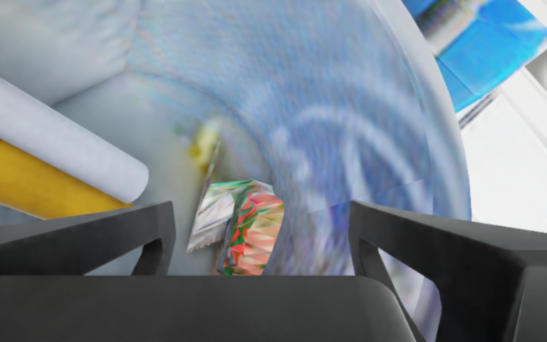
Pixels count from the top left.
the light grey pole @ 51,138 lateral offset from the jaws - 9.8 cm to the left
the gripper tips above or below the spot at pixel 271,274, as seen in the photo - Above
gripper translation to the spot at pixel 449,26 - 19.5 cm to the right, then 6.4 cm up, then 31.1 cm forward
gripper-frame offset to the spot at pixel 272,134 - 0.3 cm to the right, then 1.8 cm down, then 17.2 cm forward
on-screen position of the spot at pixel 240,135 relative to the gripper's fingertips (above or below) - Above
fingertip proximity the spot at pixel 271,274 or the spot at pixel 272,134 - The spot at pixel 271,274
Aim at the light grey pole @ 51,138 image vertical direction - Up
